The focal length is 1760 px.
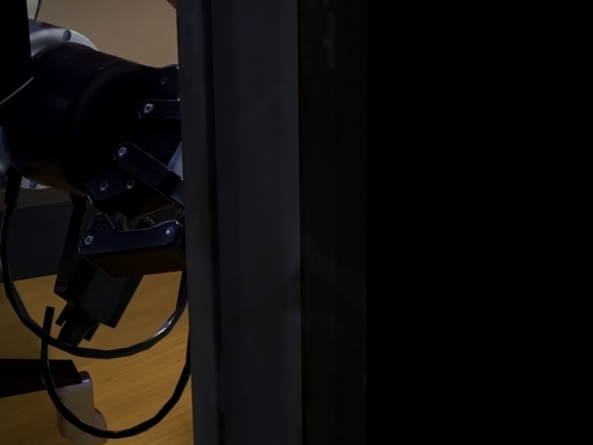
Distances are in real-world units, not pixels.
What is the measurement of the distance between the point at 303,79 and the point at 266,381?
135 mm

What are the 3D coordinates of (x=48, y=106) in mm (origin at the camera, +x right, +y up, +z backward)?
(-124, 58, -880)

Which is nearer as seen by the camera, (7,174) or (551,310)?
(551,310)

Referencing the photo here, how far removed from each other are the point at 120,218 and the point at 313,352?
16.8 cm

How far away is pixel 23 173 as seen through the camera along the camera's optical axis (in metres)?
0.917

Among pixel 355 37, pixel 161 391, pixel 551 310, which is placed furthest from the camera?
pixel 161 391

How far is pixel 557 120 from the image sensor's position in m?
0.738

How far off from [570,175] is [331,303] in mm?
121

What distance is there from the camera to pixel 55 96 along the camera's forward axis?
880 millimetres

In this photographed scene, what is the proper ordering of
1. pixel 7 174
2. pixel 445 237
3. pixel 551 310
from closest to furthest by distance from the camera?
1. pixel 445 237
2. pixel 551 310
3. pixel 7 174

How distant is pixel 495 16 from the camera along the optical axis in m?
0.691

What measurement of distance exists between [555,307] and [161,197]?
0.206 meters

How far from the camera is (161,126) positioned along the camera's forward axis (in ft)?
2.851

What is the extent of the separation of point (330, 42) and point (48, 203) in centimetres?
68.3

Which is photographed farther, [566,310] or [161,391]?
[161,391]

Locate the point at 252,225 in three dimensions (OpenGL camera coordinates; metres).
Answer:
(-0.018, -0.001, -0.718)

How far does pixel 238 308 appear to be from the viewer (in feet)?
2.398

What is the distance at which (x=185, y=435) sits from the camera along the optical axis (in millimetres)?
2617

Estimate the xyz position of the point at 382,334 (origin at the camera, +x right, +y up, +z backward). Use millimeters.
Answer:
(34, -45, -702)

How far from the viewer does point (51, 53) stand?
905mm

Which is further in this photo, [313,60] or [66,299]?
[66,299]

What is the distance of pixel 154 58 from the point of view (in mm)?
1558

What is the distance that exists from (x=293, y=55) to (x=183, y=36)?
50 millimetres
